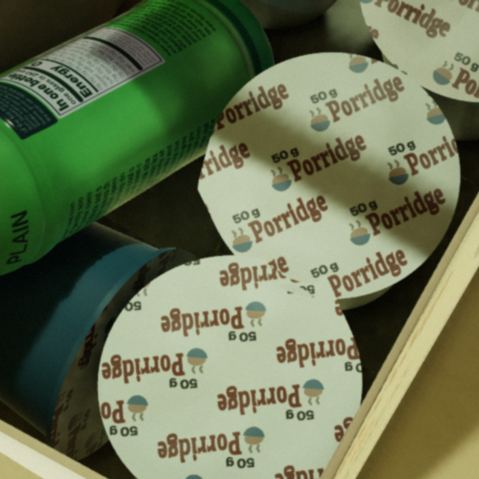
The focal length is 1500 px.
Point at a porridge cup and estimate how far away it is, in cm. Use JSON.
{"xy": [281, 196], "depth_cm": 55.4}
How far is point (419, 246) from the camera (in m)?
0.55
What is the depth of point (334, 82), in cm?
56.3
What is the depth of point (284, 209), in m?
0.55
